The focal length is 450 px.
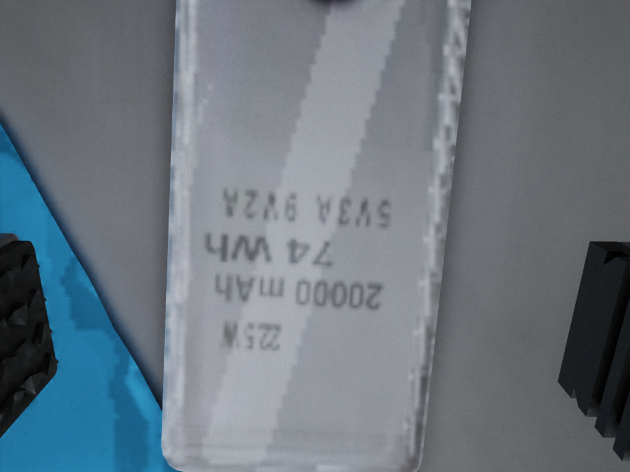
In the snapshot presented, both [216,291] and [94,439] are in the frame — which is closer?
[216,291]

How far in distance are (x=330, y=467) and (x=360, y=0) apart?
4.42 inches

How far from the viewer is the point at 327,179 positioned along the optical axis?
0.346 ft

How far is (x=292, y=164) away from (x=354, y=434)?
2.70 inches

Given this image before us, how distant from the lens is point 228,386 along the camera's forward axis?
0.364ft

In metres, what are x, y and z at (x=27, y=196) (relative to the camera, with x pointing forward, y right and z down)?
(0.129, -0.082, -0.011)

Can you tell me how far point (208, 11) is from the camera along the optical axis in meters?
0.100

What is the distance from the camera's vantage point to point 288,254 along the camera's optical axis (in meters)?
0.107

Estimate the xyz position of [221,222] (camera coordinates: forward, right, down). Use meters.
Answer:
(0.106, -0.022, -0.003)

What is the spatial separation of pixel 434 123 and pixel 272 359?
6.8 cm

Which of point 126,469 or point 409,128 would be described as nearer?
point 409,128

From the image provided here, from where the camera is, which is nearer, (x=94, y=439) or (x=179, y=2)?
(x=179, y=2)

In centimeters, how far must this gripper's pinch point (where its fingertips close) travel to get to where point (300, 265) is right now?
4.0

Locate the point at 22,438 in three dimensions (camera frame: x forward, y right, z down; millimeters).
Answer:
(136, -88, 61)

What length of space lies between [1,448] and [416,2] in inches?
6.65

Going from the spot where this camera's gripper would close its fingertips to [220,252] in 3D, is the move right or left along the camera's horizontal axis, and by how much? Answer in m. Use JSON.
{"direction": "left", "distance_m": 0.023}

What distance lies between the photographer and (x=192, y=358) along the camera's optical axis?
110 millimetres

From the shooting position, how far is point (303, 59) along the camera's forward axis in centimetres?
10.2

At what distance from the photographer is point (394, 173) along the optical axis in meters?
0.106

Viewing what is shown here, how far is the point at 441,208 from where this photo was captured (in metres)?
0.108

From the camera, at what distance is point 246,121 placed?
10.3 cm

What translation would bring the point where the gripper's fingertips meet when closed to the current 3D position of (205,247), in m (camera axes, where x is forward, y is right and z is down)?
(0.038, -0.026, -0.009)

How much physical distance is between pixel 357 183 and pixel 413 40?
0.034m

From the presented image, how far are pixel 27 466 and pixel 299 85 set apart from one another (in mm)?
138

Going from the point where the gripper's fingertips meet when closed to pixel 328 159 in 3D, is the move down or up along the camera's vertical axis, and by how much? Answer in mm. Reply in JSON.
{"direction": "up", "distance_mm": 29}
